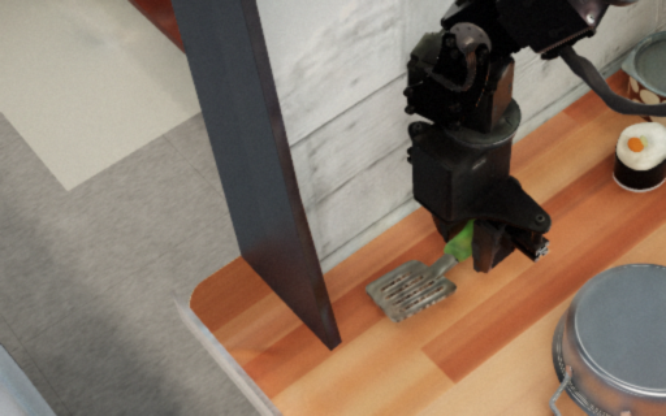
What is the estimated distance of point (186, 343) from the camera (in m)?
1.256

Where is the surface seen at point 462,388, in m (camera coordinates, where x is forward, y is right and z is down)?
(0.596, 0.071, 0.099)

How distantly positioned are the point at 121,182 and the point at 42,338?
245mm

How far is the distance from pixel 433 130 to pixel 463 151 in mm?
20

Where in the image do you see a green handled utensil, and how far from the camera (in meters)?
[457, 246], 0.603 meters

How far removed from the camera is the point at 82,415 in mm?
1210

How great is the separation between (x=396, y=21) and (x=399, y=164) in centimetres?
10.8

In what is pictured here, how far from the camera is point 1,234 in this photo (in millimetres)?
1387

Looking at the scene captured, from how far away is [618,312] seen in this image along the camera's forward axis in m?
0.580

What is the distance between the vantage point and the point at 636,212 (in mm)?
660

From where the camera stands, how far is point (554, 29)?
0.426m

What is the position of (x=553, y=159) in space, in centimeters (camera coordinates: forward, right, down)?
(69.2, 14.1, -3.1)

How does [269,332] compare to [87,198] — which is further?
[87,198]

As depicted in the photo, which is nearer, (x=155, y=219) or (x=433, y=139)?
(x=433, y=139)

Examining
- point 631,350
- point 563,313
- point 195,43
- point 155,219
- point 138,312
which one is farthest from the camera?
point 155,219

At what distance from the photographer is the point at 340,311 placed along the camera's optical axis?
63.6 cm

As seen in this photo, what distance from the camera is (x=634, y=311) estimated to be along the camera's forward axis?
0.580 meters

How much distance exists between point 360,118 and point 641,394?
0.669 feet
